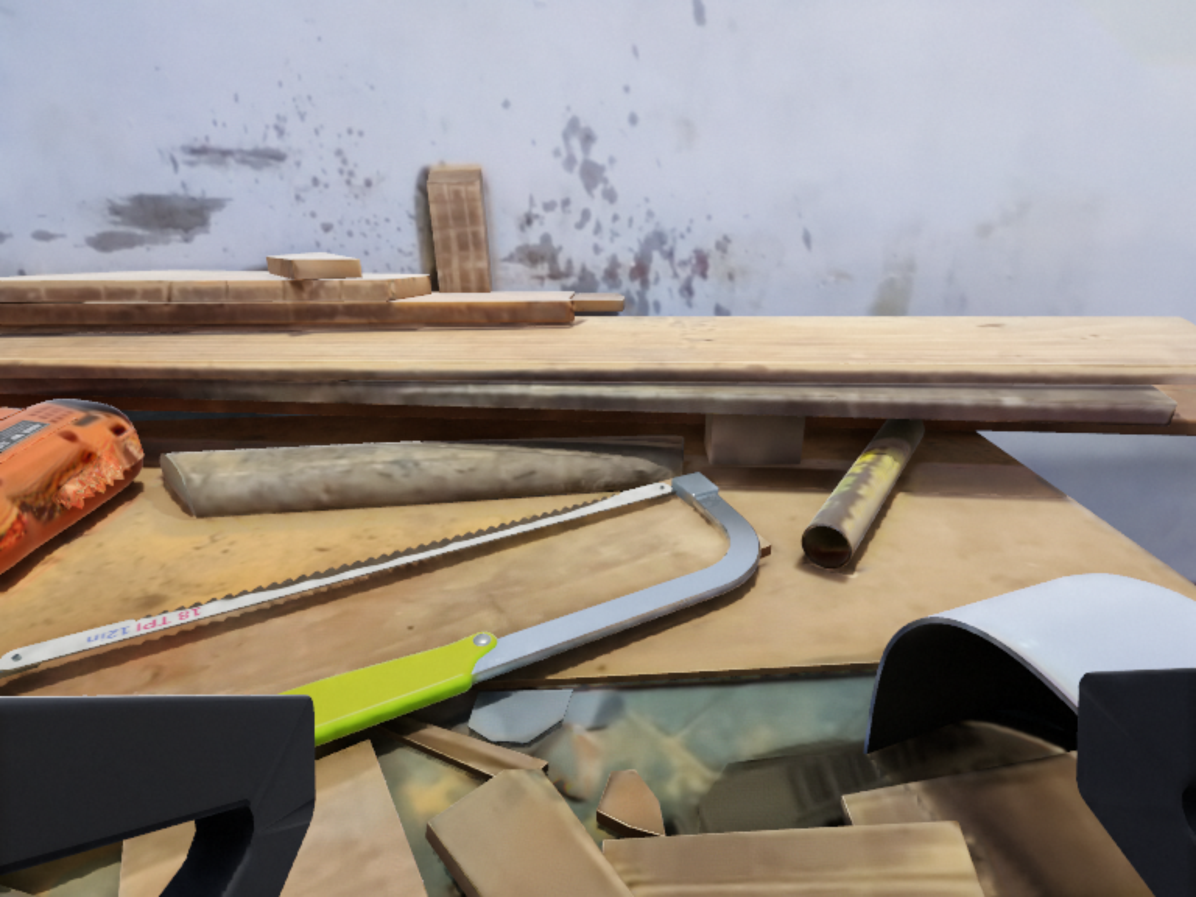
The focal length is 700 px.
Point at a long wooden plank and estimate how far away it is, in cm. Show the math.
Location: (746, 399)
Edges: (172, 378), (1177, 406)
Span in the image = sqrt((1177 - 172)**2 + (406 - 378)**2) = 1005 px
Real span ~ 59.9 cm
Distance from the camera = focal length * real span / span in the image = 700 * 59.9 / 1005 = 41.7 cm
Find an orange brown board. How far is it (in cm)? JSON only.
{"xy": [435, 309], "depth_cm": 48.1}
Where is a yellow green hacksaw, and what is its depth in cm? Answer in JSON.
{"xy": [397, 684], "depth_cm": 26.3}
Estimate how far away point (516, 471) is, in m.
0.43
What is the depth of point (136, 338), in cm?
48.0
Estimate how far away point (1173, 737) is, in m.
0.07
